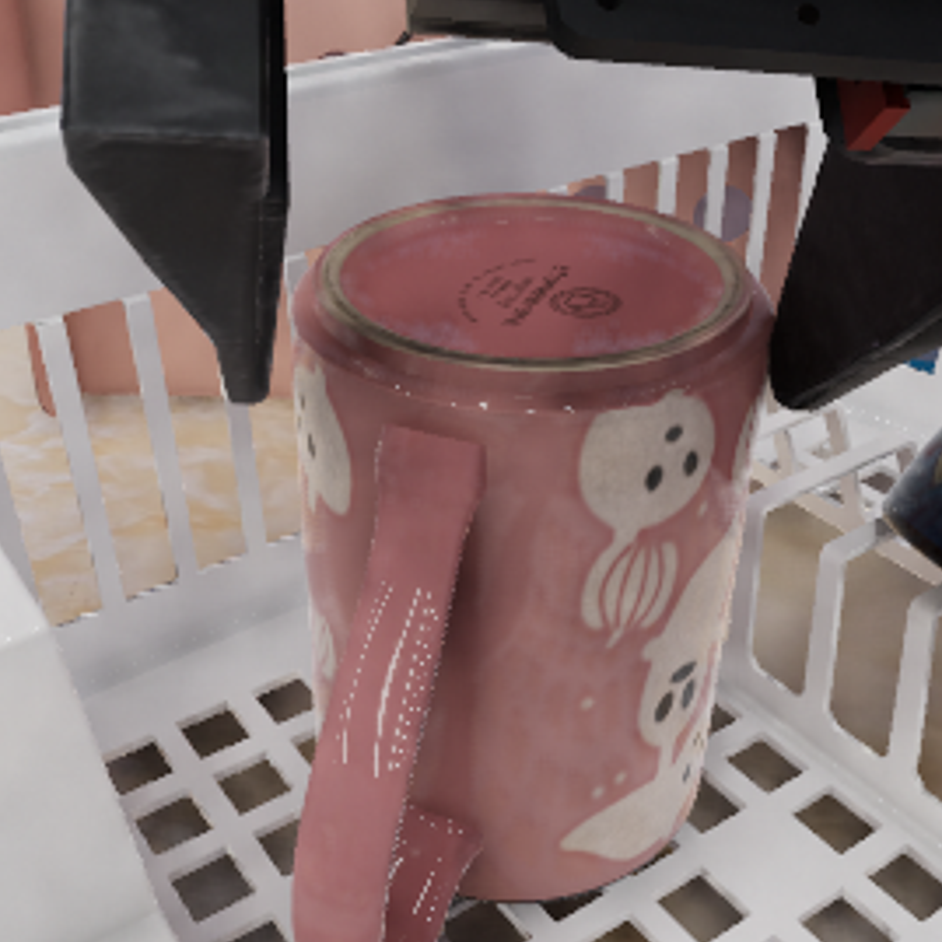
How big is the pink mug along its longest side?
a. 0.23 m
b. 0.14 m
c. 0.09 m
d. 0.36 m
b. 0.14 m
the pink mug how wide
a. 0.08 m
b. 0.05 m
c. 0.01 m
d. 0.03 m
a. 0.08 m
Estimate depth: the pink mug.
a. 0.18 m
b. 0.27 m
a. 0.18 m
